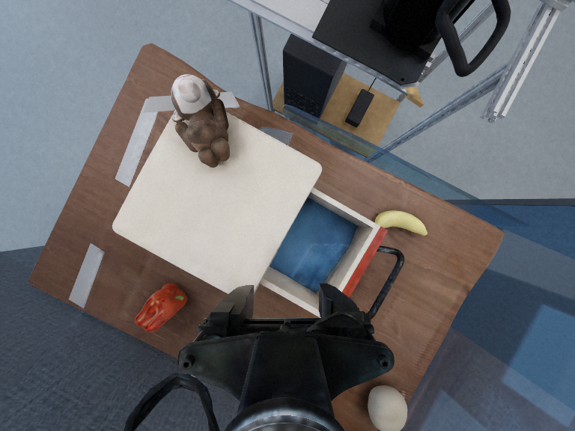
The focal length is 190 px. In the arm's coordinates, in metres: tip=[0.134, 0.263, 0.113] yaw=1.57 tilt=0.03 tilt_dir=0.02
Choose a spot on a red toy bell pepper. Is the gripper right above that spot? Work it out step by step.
Red toy bell pepper: at (164, 304)
Where the gripper would land: (286, 265)
Offset right in the picture ~ -0.160 m
Offset up in the picture ~ -0.049 m
Picture right, in the arm's axes = (cos(yaw), sin(yaw)) = (cos(1.57), sin(1.57)) = (0.001, 1.000)
Picture up, in the arm's axes = (-sin(yaw), cos(yaw)) = (-1.000, 0.001)
Move = offset right * picture right + offset up * picture up = -0.160 * (0.001, 1.000) + (-0.049) * (-1.000, 0.001) = (0.049, -0.160) m
New position = tip + move = (0.134, 0.263) + (0.049, -0.160) = (0.183, 0.103) m
Distance to move = sqrt(0.049**2 + (-0.160)**2) = 0.167 m
Lined up (within 0.02 m)? 0.167 >= 0.02, so no
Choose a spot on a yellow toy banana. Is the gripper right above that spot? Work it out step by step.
Yellow toy banana: at (409, 222)
Where the gripper would land: (286, 265)
Offset right in the picture ~ 0.169 m
Offset up in the picture ~ 0.054 m
Picture right, in the arm's axes = (cos(yaw), sin(yaw)) = (cos(1.57), sin(1.57)) = (0.001, 1.000)
Picture up, in the arm's axes = (-sin(yaw), cos(yaw)) = (-1.000, 0.001)
Move = offset right * picture right + offset up * picture up = 0.169 * (0.001, 1.000) + 0.054 * (-1.000, 0.001) = (-0.054, 0.169) m
New position = tip + move = (0.134, 0.263) + (-0.054, 0.169) = (0.080, 0.432) m
Distance to move = sqrt((-0.054)**2 + 0.169**2) = 0.177 m
Lined up (within 0.02 m)? 0.177 >= 0.02, so no
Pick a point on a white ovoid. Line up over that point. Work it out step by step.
White ovoid: at (391, 412)
Where the gripper would land: (286, 265)
Offset right in the picture ~ 0.138 m
Offset up in the picture ~ -0.198 m
Picture right, in the arm's axes = (cos(yaw), sin(yaw)) = (cos(1.57), sin(1.57)) = (0.001, 1.000)
Picture up, in the arm's axes = (-sin(yaw), cos(yaw)) = (-1.000, 0.001)
Move = offset right * picture right + offset up * picture up = 0.138 * (0.001, 1.000) + (-0.198) * (-1.000, 0.001) = (0.198, 0.138) m
New position = tip + move = (0.134, 0.263) + (0.198, 0.138) = (0.332, 0.401) m
Distance to move = sqrt(0.198**2 + 0.138**2) = 0.241 m
Already lined up (within 0.02 m)? 0.241 >= 0.02, so no
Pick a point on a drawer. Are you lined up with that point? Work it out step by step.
Drawer: at (361, 258)
Where the gripper would land: (286, 265)
Offset right in the picture ~ 0.077 m
Offset up in the picture ~ 0.021 m
Picture right, in the arm's axes = (cos(yaw), sin(yaw)) = (cos(1.57), sin(1.57)) = (0.001, 1.000)
Picture up, in the arm's axes = (-sin(yaw), cos(yaw)) = (-1.000, 0.001)
Move = offset right * picture right + offset up * picture up = 0.077 * (0.001, 1.000) + 0.021 * (-1.000, 0.001) = (-0.021, 0.077) m
New position = tip + move = (0.134, 0.263) + (-0.021, 0.077) = (0.113, 0.340) m
Distance to move = sqrt((-0.021)**2 + 0.077**2) = 0.080 m
Lined up (within 0.02 m)? 0.080 >= 0.02, so no
